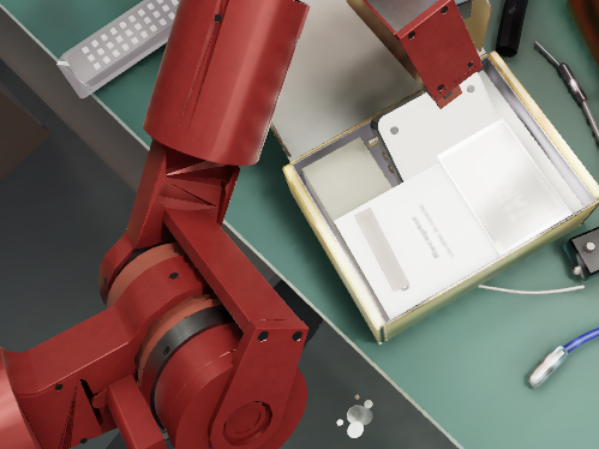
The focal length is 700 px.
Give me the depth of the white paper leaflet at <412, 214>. about 59.2 cm
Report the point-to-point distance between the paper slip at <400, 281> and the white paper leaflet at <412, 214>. about 5.8 cm
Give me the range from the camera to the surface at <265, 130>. about 38.9 cm
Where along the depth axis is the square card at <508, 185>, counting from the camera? about 58.5 cm
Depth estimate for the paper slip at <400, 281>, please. about 58.0 cm
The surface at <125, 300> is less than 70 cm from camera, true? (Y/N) Y
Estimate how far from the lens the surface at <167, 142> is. about 37.0 cm
